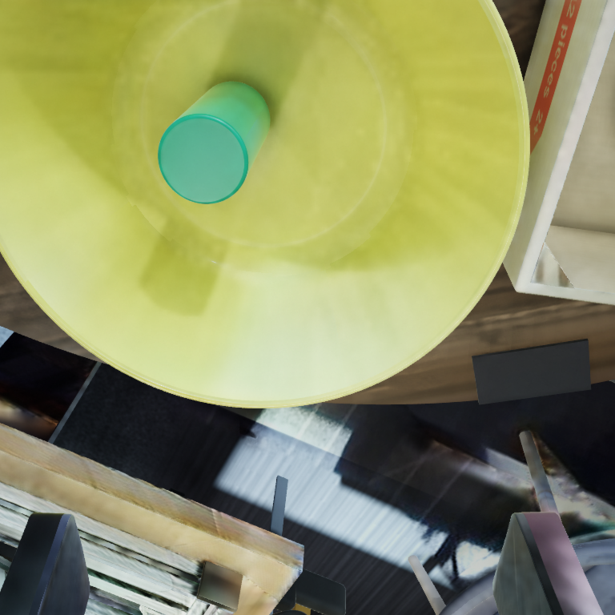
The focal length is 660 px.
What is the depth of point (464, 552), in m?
1.83
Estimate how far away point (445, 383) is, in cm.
31.4
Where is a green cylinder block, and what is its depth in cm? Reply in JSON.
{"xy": [223, 156], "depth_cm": 20.3}
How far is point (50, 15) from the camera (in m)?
0.21
